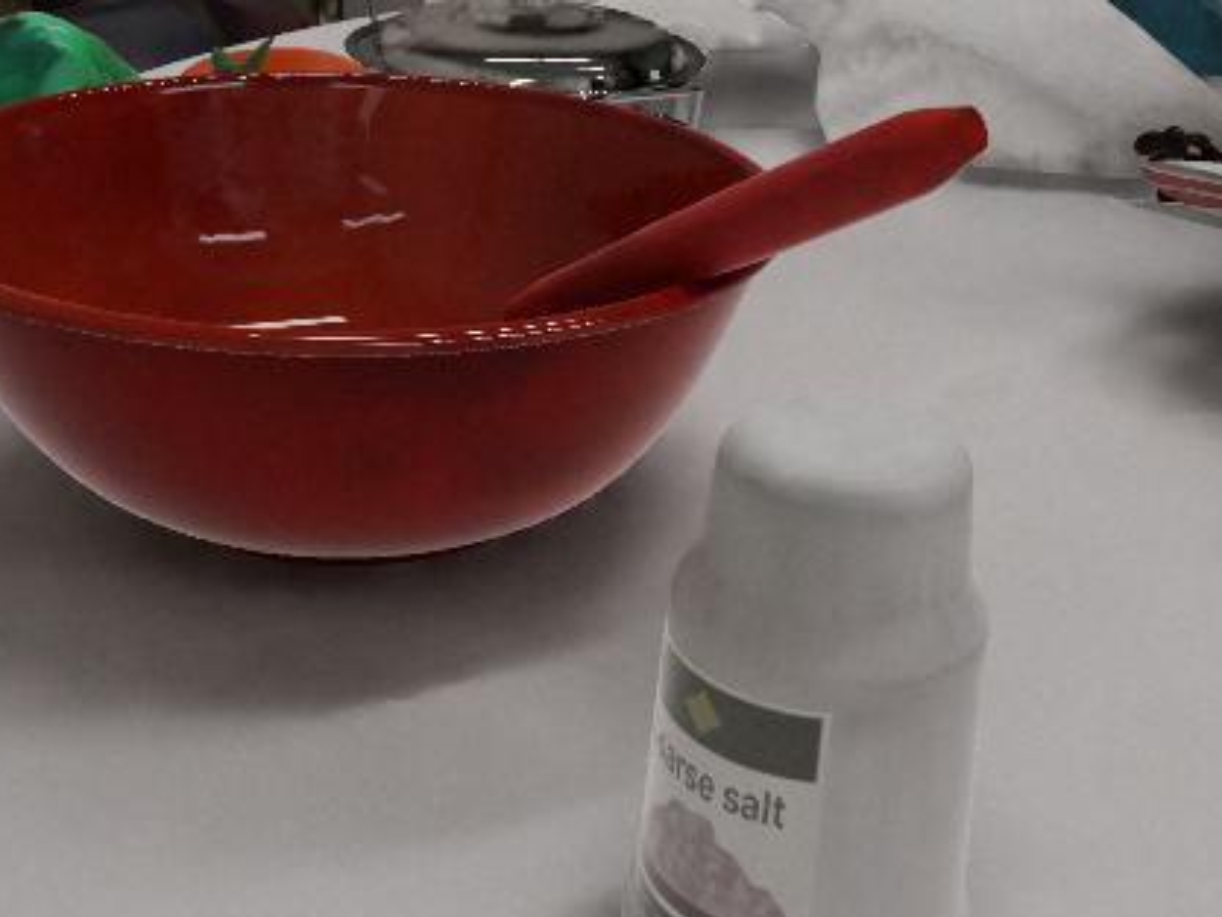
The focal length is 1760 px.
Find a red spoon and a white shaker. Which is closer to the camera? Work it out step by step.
Red spoon: at (780, 206), depth ≈ 26.3 cm
White shaker: at (880, 651), depth ≈ 19.2 cm
Compare the depths: 19.2 < 26.3
Closer to the camera: white shaker
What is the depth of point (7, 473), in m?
0.33
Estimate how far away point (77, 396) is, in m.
0.27
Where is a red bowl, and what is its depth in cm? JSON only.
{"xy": [247, 300], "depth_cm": 37.7}
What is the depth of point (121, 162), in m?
0.36
